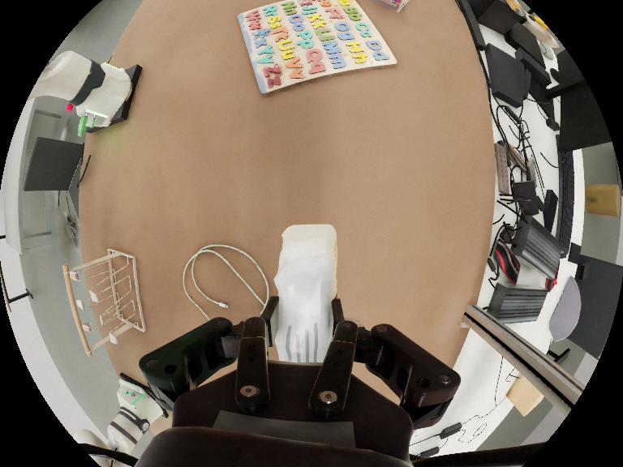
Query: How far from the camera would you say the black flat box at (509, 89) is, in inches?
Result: 12.0
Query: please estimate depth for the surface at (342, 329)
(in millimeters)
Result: 107
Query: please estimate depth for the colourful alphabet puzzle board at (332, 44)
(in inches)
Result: 13.1
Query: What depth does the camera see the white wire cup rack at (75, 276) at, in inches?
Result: 11.2
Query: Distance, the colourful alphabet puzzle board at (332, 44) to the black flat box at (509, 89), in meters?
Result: 0.482
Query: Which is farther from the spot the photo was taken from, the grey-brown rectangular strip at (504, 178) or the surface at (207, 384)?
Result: grey-brown rectangular strip at (504, 178)
